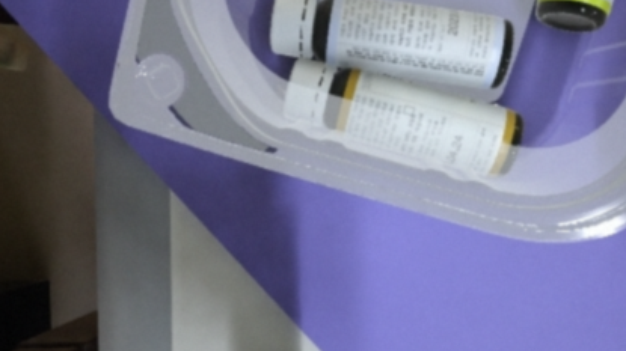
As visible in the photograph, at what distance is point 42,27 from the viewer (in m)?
0.239

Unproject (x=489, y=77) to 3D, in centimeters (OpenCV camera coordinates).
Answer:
(5.8, -3.2, 20.7)

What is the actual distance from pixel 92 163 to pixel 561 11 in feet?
2.875

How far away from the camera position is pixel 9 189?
0.985m

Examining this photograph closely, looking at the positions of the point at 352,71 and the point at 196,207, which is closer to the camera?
the point at 352,71

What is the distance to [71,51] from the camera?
0.783 feet

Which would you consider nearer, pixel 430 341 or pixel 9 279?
pixel 430 341

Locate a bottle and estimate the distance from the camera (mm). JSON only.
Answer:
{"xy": [299, 24], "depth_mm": 208}

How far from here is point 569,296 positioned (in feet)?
0.739

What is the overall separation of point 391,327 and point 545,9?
0.402 ft

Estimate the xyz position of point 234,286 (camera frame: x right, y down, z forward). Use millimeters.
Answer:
(-29, 42, 235)

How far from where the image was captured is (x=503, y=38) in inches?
8.00

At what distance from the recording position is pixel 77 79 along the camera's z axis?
0.782 ft

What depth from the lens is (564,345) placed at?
0.225 metres

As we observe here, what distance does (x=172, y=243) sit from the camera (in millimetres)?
237

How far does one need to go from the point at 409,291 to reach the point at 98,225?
125mm

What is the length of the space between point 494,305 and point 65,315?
88.6 cm
